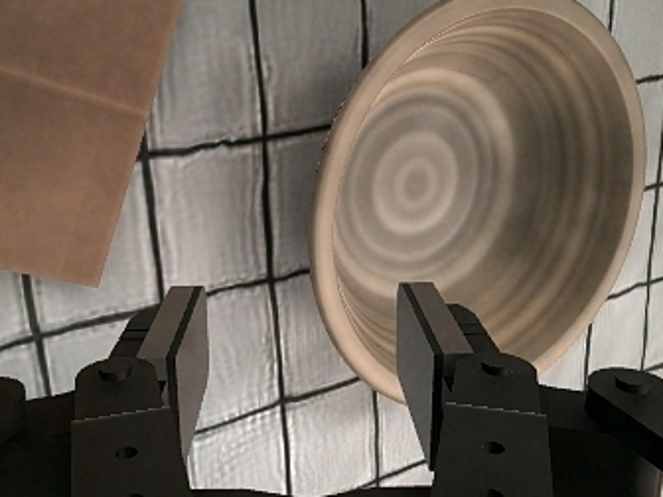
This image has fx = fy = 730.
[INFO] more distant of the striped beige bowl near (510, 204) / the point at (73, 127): The striped beige bowl near (510, 204).
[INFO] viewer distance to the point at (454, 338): 13 centimetres.
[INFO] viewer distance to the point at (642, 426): 10 centimetres.
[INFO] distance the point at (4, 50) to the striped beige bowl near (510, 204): 18 centimetres.
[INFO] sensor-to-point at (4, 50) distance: 18 centimetres.
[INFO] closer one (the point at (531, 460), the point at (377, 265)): The point at (531, 460).
